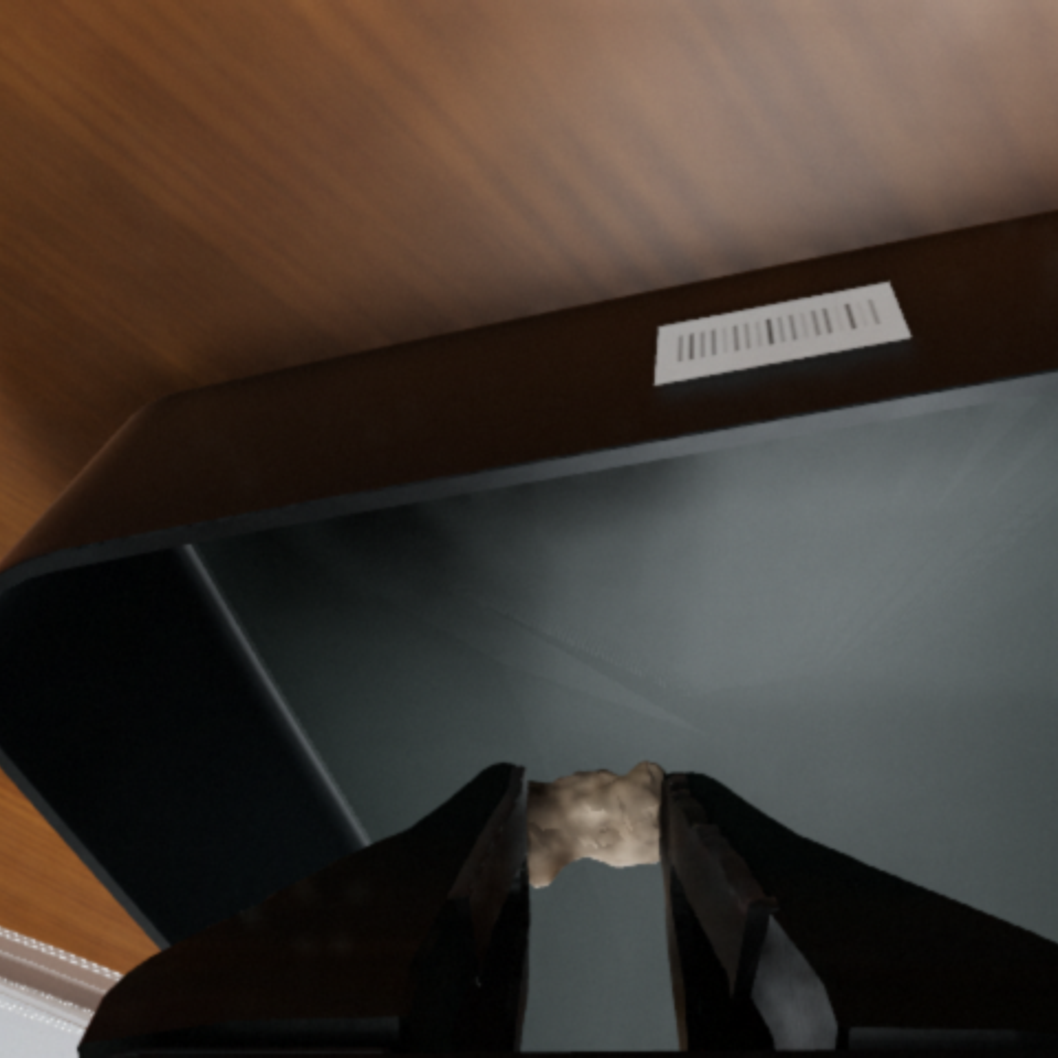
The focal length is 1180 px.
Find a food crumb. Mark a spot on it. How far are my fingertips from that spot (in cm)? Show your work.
Where the fingertips would meet: at (598, 821), depth ≈ 15.0 cm
Food crumb: at (583, 810), depth ≈ 14.7 cm
Ahead = object depth - fingertip depth = 14.7 - 15.0 = -0.3 cm
Right of the fingertips ≈ -0.2 cm
Down from the fingertips ≈ -0.2 cm
Distance = √(ahead² + right² + down²) = √((-0.3)² + (-0.2)² + (-0.2)²) = 0.4 cm
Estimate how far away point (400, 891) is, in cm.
9.2
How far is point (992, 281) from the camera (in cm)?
12.5
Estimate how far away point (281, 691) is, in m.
0.20
